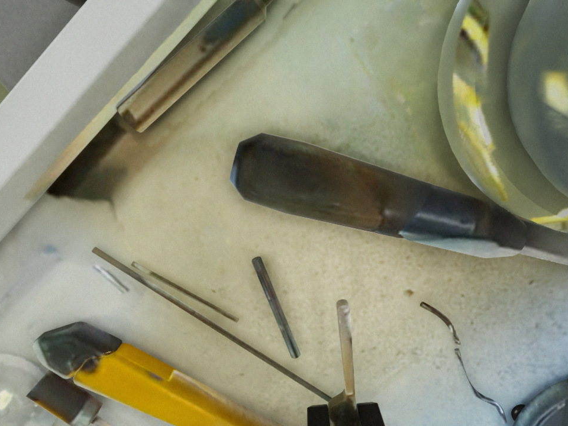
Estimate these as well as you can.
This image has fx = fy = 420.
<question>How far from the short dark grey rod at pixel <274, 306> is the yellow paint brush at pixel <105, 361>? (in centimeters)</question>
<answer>7.9 cm</answer>
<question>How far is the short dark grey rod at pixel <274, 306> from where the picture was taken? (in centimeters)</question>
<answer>19.1 cm</answer>
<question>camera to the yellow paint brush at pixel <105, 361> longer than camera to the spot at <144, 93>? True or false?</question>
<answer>true</answer>
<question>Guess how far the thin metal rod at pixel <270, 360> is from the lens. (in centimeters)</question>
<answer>20.0 cm</answer>
